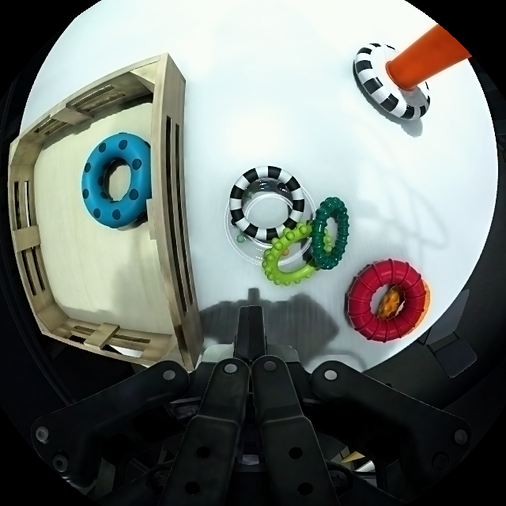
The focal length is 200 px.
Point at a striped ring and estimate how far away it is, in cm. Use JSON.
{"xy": [234, 198], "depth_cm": 15.3}
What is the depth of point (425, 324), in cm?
22.7
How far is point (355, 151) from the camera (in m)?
0.170
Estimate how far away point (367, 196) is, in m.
0.182
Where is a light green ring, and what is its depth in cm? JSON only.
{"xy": [277, 243], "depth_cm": 15.3}
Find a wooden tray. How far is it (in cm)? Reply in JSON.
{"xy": [145, 310], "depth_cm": 21.5}
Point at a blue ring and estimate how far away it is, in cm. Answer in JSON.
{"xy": [130, 149], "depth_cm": 14.3}
